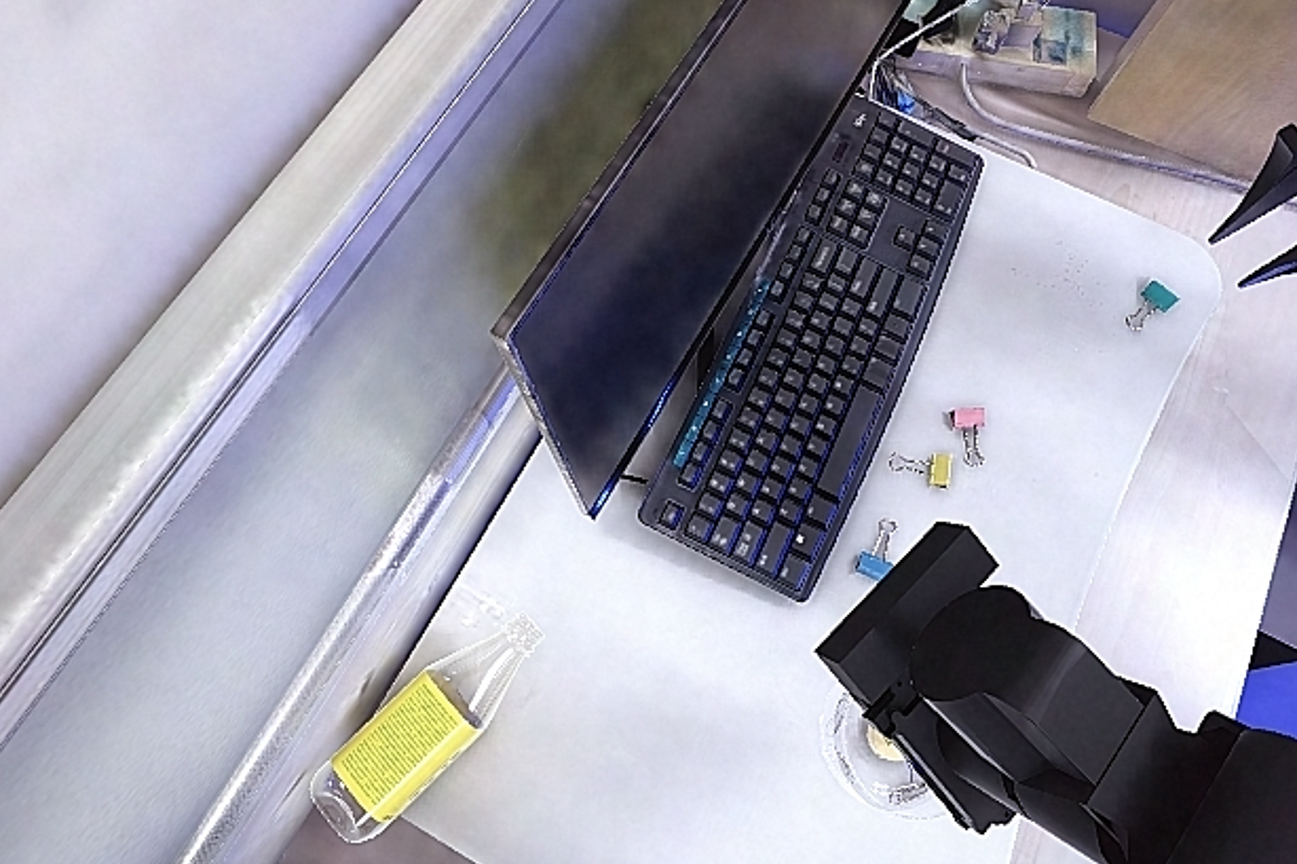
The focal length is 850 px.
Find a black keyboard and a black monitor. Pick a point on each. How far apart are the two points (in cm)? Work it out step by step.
Black keyboard: at (835, 374), depth ≈ 69.3 cm
Black monitor: at (812, 20), depth ≈ 46.3 cm
Offset in the image plane ≈ 20.3 cm
Depth offset = 69.3 - 46.3 = 23.0 cm
Straight-line distance = √(offset in the image plane² + depth offset²) = √(20.3² + 23.0²) = 30.7 cm
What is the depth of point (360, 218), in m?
0.34
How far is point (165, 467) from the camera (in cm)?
29.7
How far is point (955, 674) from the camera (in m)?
0.33
